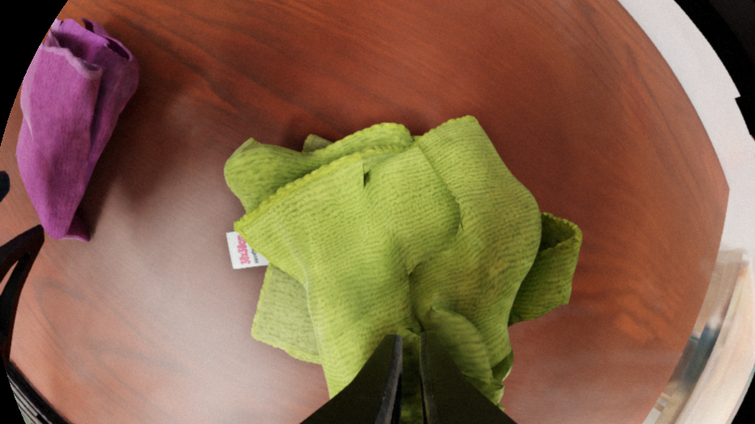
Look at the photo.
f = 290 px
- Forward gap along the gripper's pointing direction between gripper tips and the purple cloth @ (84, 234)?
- 36mm from the fingertips.
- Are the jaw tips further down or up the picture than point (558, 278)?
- The jaw tips are further down in the picture.
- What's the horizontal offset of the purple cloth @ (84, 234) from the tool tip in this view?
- My estimate is 236mm to the left.
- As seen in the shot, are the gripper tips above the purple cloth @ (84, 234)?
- No.
